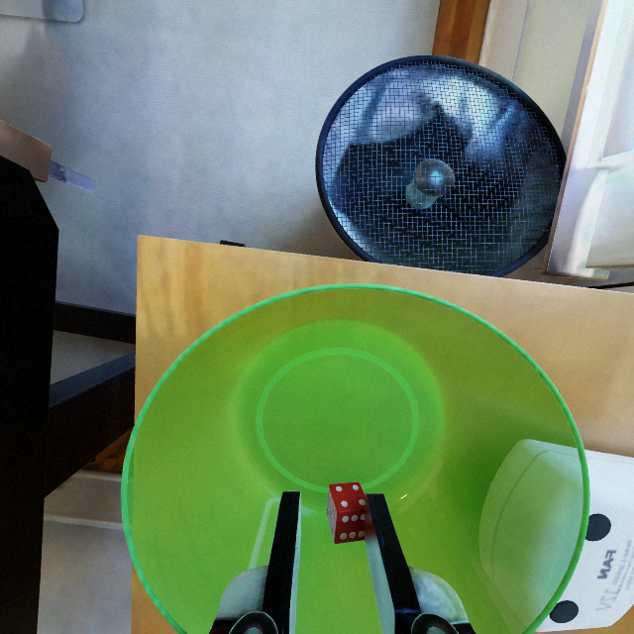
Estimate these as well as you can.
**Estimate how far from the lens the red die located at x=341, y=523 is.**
The camera is 98 mm from the red die located at x=341, y=523.

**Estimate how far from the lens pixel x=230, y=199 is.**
The camera is 821 mm from pixel x=230, y=199.

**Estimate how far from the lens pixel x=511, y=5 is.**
The camera is 648 mm from pixel x=511, y=5.

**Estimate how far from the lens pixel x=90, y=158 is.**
The camera is 807 mm from pixel x=90, y=158.

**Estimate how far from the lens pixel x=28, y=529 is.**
The camera is 242 mm from pixel x=28, y=529.

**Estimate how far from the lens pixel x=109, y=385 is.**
The camera is 344 mm from pixel x=109, y=385.

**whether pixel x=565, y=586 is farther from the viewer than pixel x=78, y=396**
no

